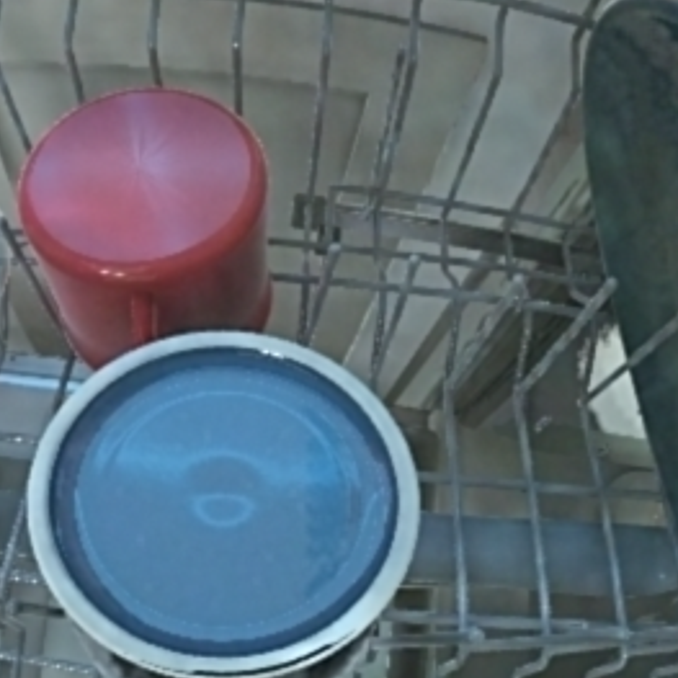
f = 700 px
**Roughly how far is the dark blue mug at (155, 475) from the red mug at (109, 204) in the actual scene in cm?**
9.2 cm.

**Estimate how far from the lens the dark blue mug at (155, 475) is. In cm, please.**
14.3 cm.

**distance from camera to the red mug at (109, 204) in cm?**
19.6 cm.

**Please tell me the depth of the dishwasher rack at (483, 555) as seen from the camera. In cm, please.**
24.8 cm.

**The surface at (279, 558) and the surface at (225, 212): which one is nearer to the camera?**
The surface at (279, 558).

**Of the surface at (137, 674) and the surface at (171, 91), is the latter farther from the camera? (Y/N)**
Y.

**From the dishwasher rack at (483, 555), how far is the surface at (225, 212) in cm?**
15.3 cm.

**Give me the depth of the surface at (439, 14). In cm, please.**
33.3 cm.

